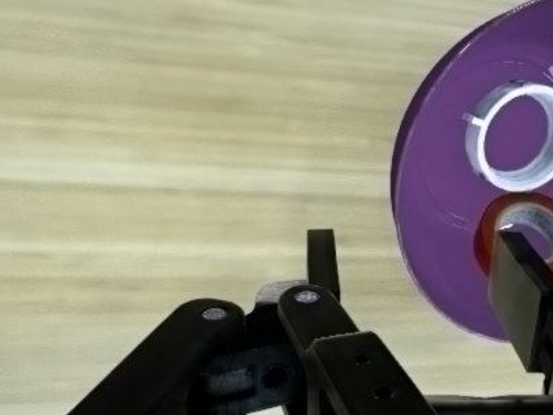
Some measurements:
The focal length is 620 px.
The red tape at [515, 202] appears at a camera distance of 308 mm.
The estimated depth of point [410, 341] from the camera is 349 mm.
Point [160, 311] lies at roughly 318 mm from the camera.
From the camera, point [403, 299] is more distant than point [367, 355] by 243 mm.
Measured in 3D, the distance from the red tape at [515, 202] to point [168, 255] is 177 mm.
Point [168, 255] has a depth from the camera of 309 mm.
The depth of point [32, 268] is 300 mm.
